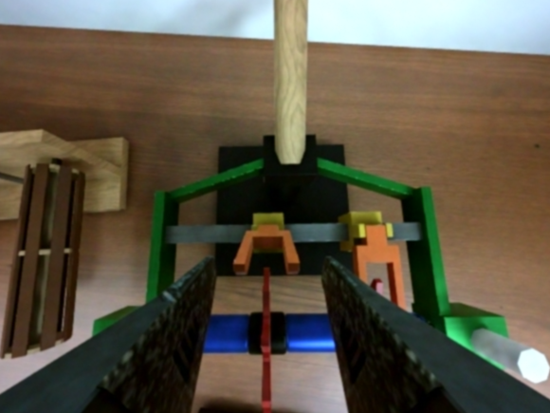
In real life, the roller is about 0.172 m long.
The pin has a width of 0.014 m.
